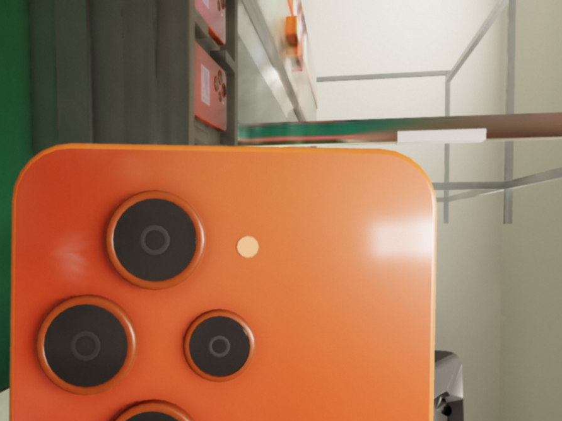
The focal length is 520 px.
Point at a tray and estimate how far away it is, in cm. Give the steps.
Location: (108, 32)
Opposite edges: (92, 72), (123, 71)
Size in the image = √((123 − 92)² + (72 − 71)²) = 31 px
Real size ≈ 3.2 cm
Depth = focal length × real size / size in the image = 520 × 3.2 / 31 = 53.7 cm
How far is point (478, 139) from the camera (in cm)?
117.4
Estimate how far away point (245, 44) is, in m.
1.59
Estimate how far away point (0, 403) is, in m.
1.60
